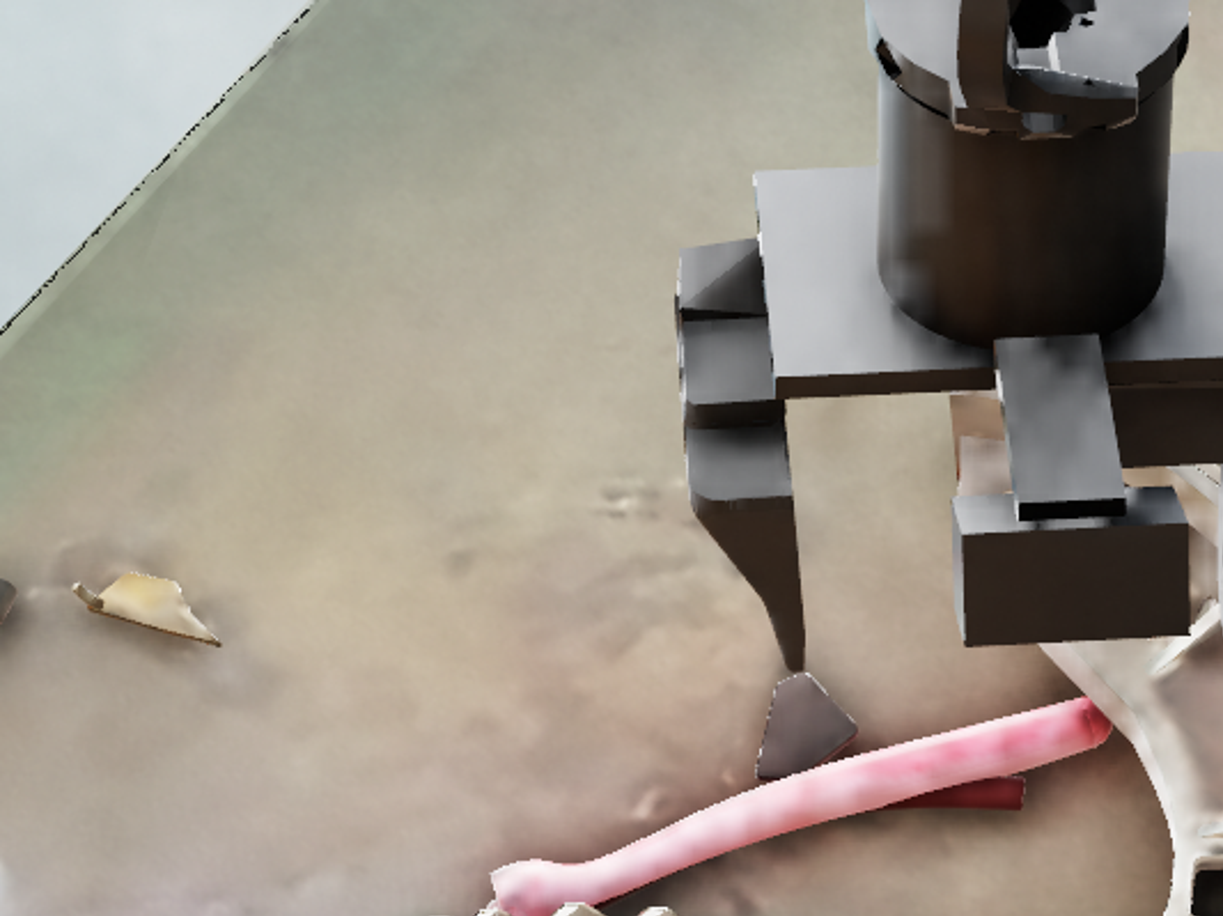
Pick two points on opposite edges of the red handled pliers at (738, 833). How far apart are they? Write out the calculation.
Real span ≈ 14.6 cm
Opposite edges: (498, 896), (1105, 739)
Apparent span = sqrt((1105 - 498)^2 + (896 - 739)^2) = 627 px
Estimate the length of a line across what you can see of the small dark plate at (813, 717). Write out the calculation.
Real span ≈ 2.3 cm
Opposite edges: (757, 762), (832, 698)
Apparent span = sqrt((832 - 757)^2 + (762 - 698)^2) = 99 px
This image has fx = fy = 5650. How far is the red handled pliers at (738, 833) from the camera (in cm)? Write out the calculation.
Distance from the camera = focal length * real span / apparent span = 5650 * 14.6 / 627 = 131.6 cm
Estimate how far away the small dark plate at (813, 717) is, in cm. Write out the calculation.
Distance from the camera = focal length * real span / apparent span = 5650 * 2.3 / 99 = 131.3 cm
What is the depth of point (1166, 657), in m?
1.28
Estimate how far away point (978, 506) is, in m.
1.06
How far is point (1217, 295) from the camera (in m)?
1.11
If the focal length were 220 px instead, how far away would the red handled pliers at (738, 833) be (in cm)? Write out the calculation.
Distance from the camera = focal length * real span / apparent span = 220 * 14.6 / 627 = 5.1 cm
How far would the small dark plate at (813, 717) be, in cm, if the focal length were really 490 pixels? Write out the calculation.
Distance from the camera = focal length * real span / apparent span = 490 * 2.3 / 99 = 11.4 cm
